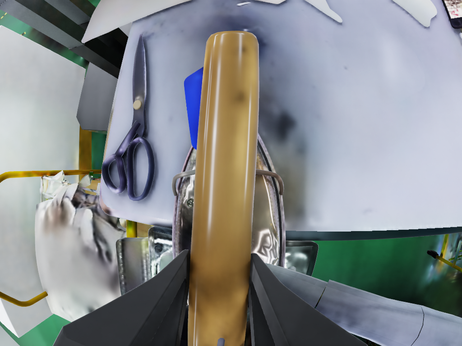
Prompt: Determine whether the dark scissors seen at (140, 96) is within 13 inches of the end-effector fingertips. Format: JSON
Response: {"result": true}

